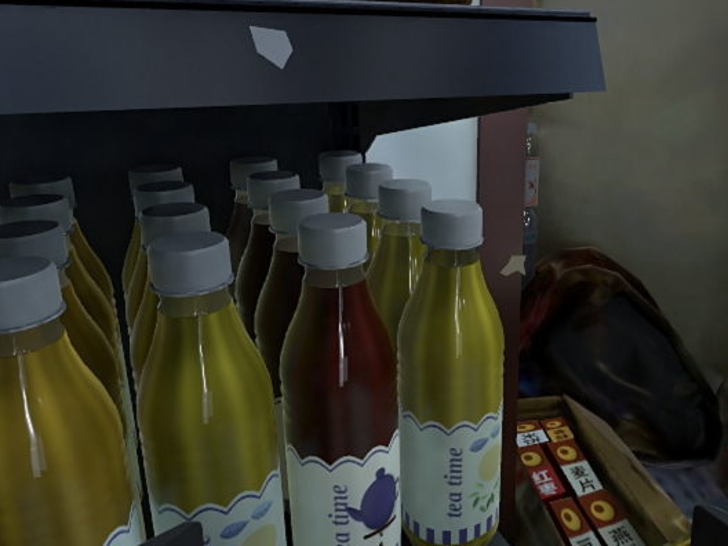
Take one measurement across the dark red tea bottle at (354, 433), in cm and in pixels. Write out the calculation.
Physical span ≈ 5.8 cm
Edge pixels: (284, 438), (398, 430)
Span in the image = sqrt((398 - 284)^2 + (438 - 430)^2) = 114 px
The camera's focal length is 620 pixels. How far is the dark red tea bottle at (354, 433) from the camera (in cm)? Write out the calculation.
Depth = focal length * physical span / span in the image = 620 * 5.8 / 114 = 31.5 cm
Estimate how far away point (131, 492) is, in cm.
27.5
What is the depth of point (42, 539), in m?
0.239
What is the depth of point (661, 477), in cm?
154.9
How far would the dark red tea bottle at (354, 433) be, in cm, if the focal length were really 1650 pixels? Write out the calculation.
Depth = focal length * physical span / span in the image = 1650 * 5.8 / 114 = 83.9 cm
